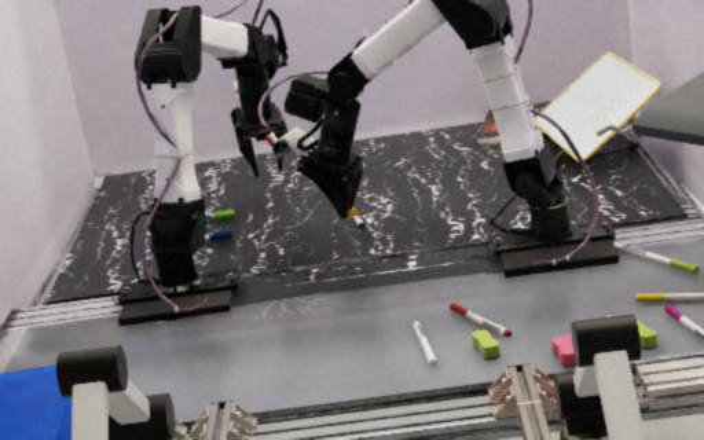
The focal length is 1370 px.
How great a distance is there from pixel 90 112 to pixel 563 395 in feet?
5.689

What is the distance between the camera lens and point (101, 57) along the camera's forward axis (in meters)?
2.936

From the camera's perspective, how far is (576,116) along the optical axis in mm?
2698

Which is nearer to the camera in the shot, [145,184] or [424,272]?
[424,272]

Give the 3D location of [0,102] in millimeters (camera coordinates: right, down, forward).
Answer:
(-632, -211, 2457)

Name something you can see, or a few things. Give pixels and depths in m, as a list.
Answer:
- lime eraser [486,343]: 1.900 m
- marker [693,268]: 2.063 m

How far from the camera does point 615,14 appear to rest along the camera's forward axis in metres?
2.940

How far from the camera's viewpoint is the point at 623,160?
260.9 cm

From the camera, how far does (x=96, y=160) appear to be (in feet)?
9.892

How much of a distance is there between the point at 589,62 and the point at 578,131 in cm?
37.8

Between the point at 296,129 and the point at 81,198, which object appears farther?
the point at 81,198

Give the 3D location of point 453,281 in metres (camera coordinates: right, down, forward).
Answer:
(0.161, 0.097, 2.174)

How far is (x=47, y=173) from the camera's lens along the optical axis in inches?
104.97

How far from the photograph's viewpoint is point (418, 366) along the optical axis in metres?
1.907

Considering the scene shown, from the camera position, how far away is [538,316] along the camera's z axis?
2.004 meters

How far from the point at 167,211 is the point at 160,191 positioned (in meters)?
0.034

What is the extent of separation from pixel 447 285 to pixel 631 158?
24.81 inches
